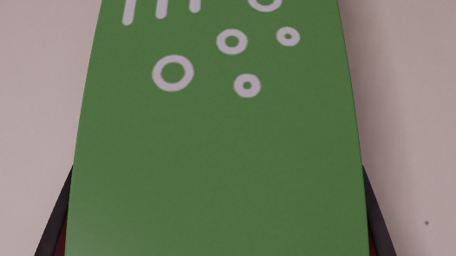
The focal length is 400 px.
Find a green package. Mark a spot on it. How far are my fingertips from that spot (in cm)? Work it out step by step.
Where the fingertips would meet: pixel (216, 194), depth ≈ 12.0 cm
Green package: pixel (189, 46), depth ≈ 11.1 cm
Ahead = object depth − fingertip depth = 11.1 − 12.0 = -0.9 cm
Right of the fingertips ≈ -0.7 cm
Down from the fingertips ≈ -4.3 cm
Distance = √(ahead² + right² + down²) = √((-0.9)² + (-0.7)² + (-4.3)²) = 4.4 cm
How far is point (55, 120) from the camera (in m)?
0.19
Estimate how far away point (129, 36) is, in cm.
11.2
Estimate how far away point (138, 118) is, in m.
0.10
